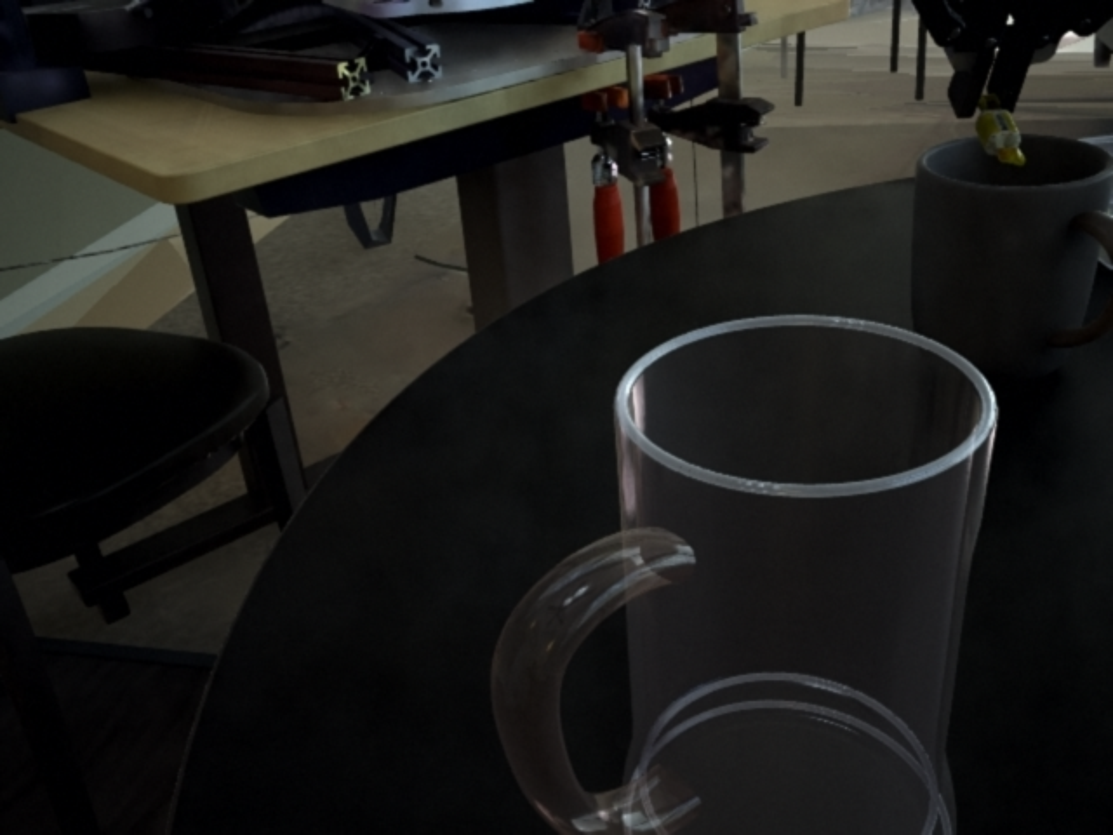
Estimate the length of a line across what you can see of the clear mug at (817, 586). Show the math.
True span ≈ 9.5 cm
Edges: (560, 561), (965, 601)
Apparent span = √((965 − 560)² + (601 − 561)²) = 407 px
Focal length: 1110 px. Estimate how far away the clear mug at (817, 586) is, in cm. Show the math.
Depth = focal length × true span / apparent span = 1110 × 9.5 / 407 = 25.9 cm
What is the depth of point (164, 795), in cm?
136.6
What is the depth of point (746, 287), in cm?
69.1
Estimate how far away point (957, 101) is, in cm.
53.9
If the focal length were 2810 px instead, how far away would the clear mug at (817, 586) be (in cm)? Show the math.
Depth = focal length × true span / apparent span = 2810 × 9.5 / 407 = 65.6 cm
